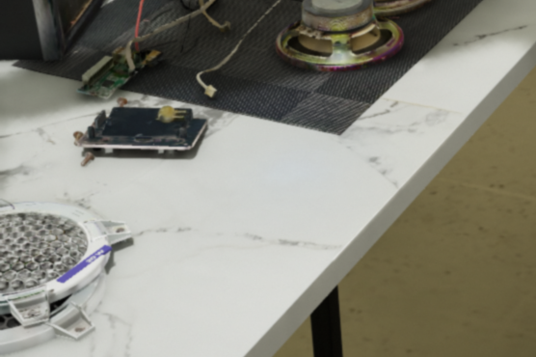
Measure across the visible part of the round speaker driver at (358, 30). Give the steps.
True size ≈ 8.7 cm
Endpoints: (282, 30), (402, 30)
Apparent size = 402 - 282 = 120 px
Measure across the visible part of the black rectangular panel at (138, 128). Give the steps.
True size ≈ 7.4 cm
Endpoints: (86, 128), (204, 128)
Apparent size = 204 - 86 = 118 px
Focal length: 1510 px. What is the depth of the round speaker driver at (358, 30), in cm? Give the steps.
Distance = focal length · true size / apparent size = 1510 · 8.7 / 120 = 109.5 cm
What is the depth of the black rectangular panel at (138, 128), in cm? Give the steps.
Distance = focal length · true size / apparent size = 1510 · 7.4 / 118 = 94.7 cm
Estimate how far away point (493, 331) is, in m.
2.093
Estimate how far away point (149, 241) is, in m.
0.869
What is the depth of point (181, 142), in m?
0.949
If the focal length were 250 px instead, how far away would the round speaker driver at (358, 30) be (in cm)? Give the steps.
Distance = focal length · true size / apparent size = 250 · 8.7 / 120 = 18.1 cm
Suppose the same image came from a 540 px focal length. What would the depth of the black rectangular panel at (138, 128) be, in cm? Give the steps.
Distance = focal length · true size / apparent size = 540 · 7.4 / 118 = 33.9 cm
